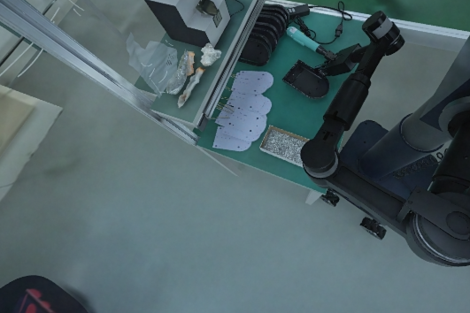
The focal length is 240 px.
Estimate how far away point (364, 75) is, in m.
0.556
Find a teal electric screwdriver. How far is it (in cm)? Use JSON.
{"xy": [306, 40], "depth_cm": 104.7}
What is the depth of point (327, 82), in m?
0.970
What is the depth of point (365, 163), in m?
1.289
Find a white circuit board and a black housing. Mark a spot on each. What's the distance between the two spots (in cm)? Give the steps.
White circuit board: pixel (247, 123), depth ≈ 97.3 cm
Black housing: pixel (301, 71), depth ≈ 101.4 cm
Difference in the image plane ≈ 31.9 cm
Depth difference = 101.4 − 97.3 = 4.1 cm
Total distance = √(difference in the image plane² + depth difference²) = √(31.9² + 4.1²) = 32.2 cm
